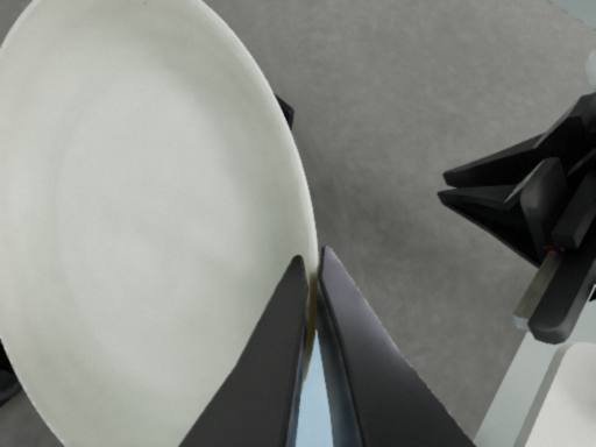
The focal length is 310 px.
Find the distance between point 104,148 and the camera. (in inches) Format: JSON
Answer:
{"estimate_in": 5.8}
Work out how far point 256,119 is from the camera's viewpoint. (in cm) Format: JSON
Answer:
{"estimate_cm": 10.6}
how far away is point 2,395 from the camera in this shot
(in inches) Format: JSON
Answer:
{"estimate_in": 9.1}
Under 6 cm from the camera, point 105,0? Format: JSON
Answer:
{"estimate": false}
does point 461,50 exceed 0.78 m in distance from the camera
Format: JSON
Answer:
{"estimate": false}
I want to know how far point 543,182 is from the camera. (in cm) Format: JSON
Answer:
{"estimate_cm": 13.4}
